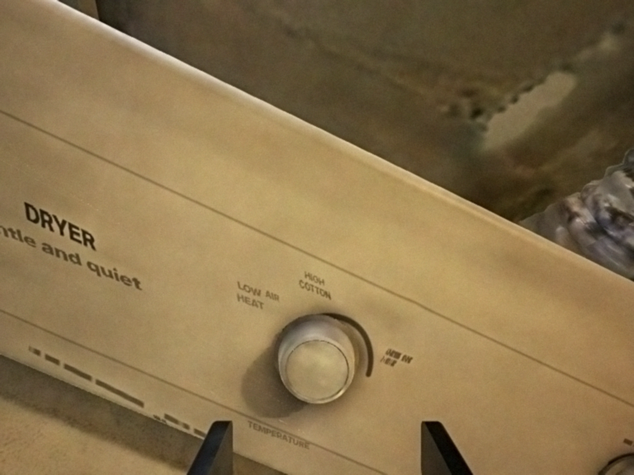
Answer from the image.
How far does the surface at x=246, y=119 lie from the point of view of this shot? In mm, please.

It's roughly 163 millimetres from the lens.

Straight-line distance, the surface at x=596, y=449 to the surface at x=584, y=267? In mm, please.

I'd say 97 millimetres.

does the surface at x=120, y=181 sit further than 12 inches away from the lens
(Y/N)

N

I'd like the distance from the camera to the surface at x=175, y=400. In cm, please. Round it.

The surface at x=175, y=400 sits about 17 centimetres away.

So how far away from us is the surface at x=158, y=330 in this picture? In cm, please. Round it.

Looks like 17 centimetres.

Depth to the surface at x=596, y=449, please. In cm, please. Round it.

Approximately 18 centimetres.

